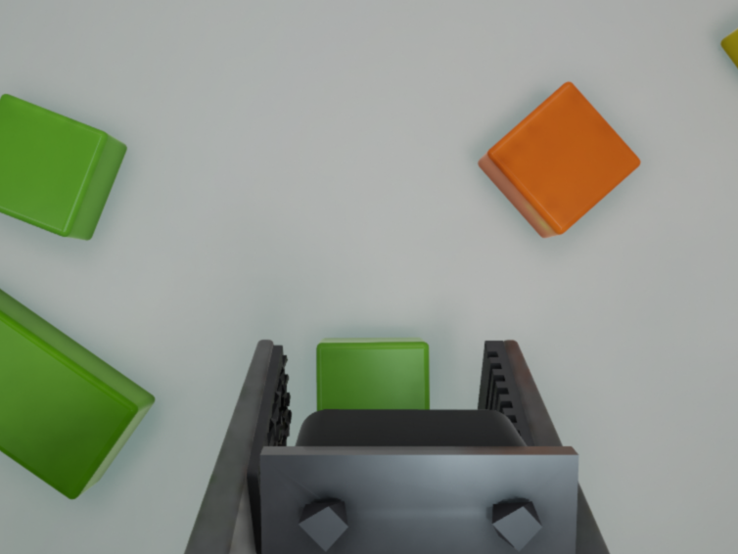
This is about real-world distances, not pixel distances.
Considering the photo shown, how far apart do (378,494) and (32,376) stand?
0.453 feet

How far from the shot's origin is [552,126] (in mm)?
167

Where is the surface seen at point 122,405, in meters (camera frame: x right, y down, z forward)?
(-0.062, 0.032, 0.165)

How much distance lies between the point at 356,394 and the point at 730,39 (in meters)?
0.140

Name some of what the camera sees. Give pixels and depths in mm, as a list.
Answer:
- long green block (66, 405): 164 mm
- small orange block (532, 156): 167 mm
- small green block (55, 157): 165 mm

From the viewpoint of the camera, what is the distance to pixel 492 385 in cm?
13.6

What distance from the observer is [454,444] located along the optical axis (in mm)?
62

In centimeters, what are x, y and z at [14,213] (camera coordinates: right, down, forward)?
(-8.9, -1.6, 16.5)

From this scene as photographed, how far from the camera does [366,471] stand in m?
0.056

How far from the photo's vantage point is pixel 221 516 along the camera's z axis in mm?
104

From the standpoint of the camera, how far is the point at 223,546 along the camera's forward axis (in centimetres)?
9.9

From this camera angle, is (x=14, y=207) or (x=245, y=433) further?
(x=14, y=207)

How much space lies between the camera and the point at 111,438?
0.164 m

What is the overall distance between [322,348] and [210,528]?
0.223ft

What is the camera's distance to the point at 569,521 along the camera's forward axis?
56mm

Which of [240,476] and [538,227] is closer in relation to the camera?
[240,476]
